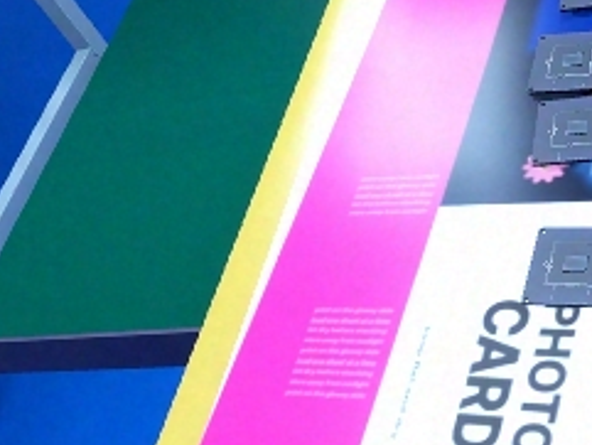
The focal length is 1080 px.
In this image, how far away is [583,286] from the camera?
39.8 centimetres

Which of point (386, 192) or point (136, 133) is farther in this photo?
point (136, 133)

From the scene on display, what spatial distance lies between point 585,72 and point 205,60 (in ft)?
1.043

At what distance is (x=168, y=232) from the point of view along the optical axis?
62.7 centimetres

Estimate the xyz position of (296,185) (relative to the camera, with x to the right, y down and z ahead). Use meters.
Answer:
(0.000, -0.017, 0.503)

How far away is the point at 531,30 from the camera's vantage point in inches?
20.15

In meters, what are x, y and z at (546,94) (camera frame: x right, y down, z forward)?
(0.112, -0.058, 0.479)

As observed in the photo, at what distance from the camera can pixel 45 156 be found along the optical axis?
193.8 centimetres

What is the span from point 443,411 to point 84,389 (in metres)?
1.434

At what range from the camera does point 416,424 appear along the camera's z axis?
38.9cm

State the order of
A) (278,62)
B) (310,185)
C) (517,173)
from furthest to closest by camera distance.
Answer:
(278,62), (310,185), (517,173)

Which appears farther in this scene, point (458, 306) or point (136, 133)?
point (136, 133)

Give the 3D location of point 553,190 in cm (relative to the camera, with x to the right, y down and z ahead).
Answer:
(10.6, -1.4, 43.8)

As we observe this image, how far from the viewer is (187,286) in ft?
1.934

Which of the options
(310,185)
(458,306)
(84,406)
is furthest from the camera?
(84,406)

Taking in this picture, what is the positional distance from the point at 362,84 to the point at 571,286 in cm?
17.7

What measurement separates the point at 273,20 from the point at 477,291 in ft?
1.154

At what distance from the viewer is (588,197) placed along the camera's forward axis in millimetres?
428

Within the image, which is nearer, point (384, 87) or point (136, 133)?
point (384, 87)

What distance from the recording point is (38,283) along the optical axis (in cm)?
65.1

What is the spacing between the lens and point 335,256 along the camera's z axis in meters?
0.462

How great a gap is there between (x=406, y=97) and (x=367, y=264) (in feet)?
0.334

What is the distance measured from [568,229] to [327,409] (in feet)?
0.388
